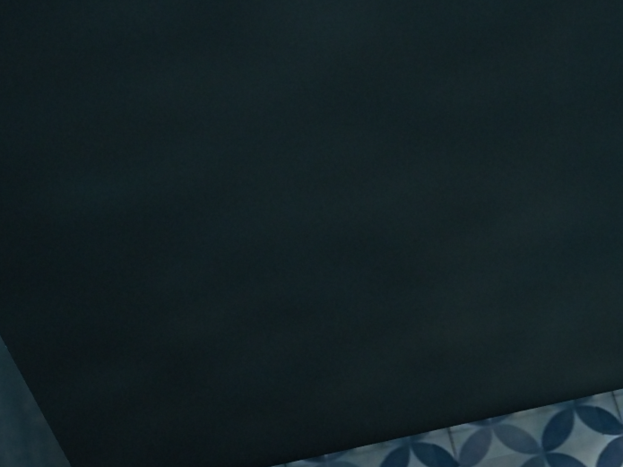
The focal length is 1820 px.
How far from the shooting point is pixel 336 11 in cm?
178.9

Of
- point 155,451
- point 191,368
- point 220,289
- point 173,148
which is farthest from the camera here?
point 155,451

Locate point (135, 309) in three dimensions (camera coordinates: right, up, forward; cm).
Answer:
(-21.3, -9.2, 220.8)

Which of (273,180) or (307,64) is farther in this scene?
(273,180)

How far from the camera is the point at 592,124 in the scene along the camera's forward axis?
2058mm

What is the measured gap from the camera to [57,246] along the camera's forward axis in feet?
6.732

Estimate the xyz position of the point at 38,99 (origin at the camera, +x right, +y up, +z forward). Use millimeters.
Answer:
(-272, 133, 1813)

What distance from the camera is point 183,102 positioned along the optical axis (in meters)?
1.866

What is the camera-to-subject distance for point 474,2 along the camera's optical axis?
1.822 m

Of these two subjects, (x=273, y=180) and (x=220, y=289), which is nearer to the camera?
(x=273, y=180)

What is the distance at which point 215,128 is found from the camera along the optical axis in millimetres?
1917

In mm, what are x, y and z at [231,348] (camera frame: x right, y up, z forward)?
(-103, -148, 2341)

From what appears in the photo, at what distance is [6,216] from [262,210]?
0.292 meters

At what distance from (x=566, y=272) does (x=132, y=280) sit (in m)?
0.573

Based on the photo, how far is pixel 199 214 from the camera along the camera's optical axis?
80.86 inches

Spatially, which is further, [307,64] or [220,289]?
[220,289]

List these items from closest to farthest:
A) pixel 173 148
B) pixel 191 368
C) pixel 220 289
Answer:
pixel 173 148, pixel 220 289, pixel 191 368

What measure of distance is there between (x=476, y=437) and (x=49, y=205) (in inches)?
36.72

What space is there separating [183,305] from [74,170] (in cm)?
34.3

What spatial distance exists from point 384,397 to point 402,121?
2.224 feet

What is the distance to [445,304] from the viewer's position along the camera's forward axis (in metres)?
2.355

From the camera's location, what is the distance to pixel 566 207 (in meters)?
2.205

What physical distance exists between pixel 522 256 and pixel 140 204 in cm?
53.3
